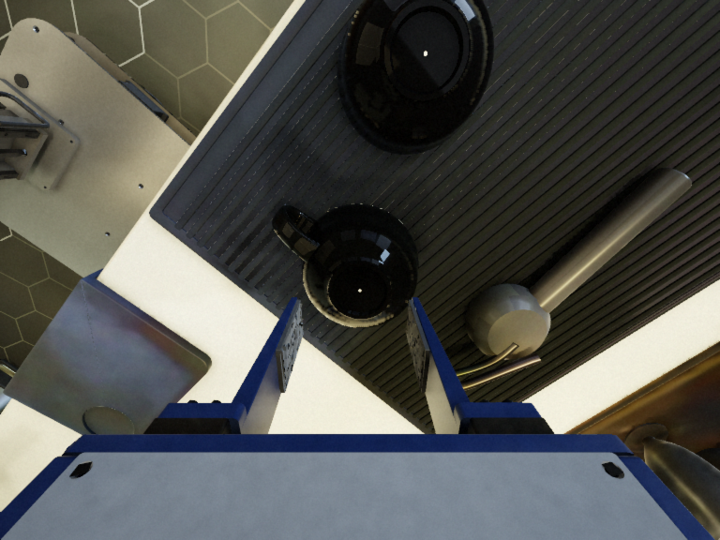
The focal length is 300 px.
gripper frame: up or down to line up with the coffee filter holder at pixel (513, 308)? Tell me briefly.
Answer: It's down in the gripper's frame.
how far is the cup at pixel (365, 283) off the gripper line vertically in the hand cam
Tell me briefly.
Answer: 0.8 centimeters up in the wrist view.
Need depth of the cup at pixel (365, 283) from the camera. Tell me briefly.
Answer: About 21.3 centimeters.
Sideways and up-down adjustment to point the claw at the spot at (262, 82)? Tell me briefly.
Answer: Move the gripper 7.0 centimeters left and 14.3 centimeters up.
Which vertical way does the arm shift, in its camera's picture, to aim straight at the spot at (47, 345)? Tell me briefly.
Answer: The gripper should go down.
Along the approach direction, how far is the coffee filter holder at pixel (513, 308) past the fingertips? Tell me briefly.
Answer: 6.5 centimeters more.
